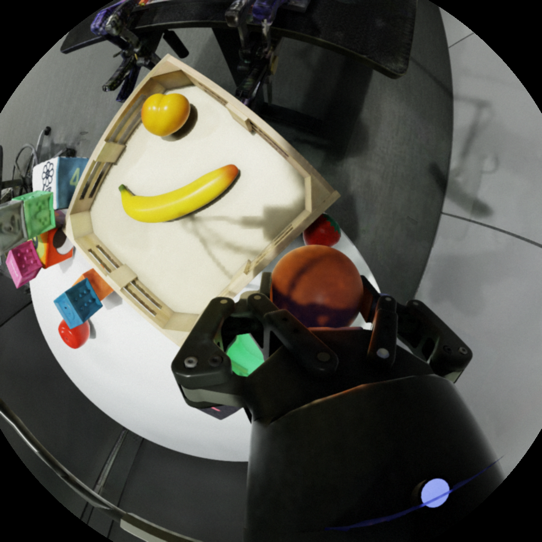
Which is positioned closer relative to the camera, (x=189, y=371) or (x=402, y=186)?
(x=189, y=371)

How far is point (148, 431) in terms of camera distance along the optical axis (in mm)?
541

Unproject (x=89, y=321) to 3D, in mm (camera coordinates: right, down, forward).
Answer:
(-407, 112, 356)

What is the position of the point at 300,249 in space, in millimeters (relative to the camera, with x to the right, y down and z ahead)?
(20, -15, 146)

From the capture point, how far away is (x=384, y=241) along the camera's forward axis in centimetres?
101.8

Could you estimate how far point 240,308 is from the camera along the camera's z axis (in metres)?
0.120

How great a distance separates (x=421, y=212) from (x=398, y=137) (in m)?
0.419

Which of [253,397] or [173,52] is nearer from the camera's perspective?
[253,397]

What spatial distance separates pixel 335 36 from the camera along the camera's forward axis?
139 mm

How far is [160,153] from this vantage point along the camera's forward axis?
9.35 inches

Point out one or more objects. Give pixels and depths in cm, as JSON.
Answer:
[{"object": "blue cube", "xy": [81, 308], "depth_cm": 22.8}, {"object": "green cube", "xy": [41, 207], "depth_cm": 16.5}, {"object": "yellow banana", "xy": [152, 205], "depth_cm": 23.0}, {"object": "yellow-orange fruit", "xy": [162, 123], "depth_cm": 18.4}, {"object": "pink cube", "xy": [28, 268], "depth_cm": 18.8}]

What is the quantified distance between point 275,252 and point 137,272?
231 mm

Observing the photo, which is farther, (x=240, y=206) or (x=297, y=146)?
(x=297, y=146)

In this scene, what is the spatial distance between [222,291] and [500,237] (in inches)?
42.20

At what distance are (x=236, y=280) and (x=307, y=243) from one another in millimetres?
96

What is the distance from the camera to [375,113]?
77.3 cm

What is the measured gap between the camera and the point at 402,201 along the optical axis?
0.936m

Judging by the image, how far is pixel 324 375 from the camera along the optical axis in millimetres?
70
